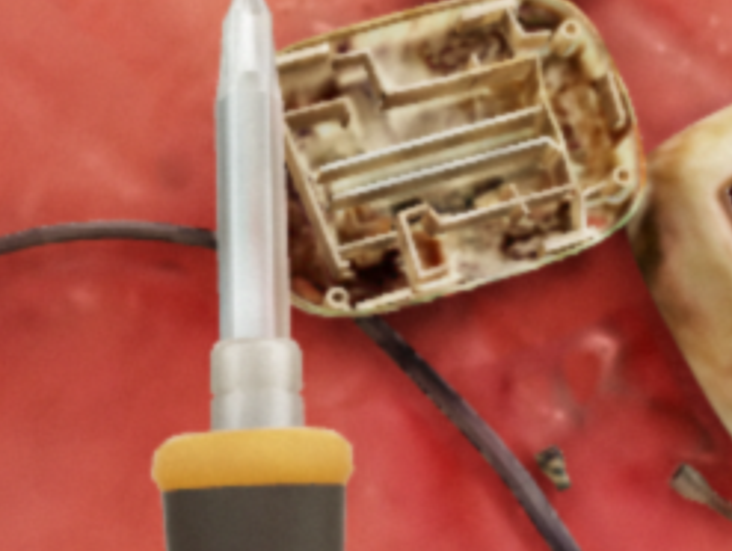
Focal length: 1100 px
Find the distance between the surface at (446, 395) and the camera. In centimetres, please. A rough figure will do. 23 cm.
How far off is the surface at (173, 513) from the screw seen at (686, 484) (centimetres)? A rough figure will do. 16 cm.
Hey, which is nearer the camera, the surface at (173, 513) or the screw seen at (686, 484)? The surface at (173, 513).
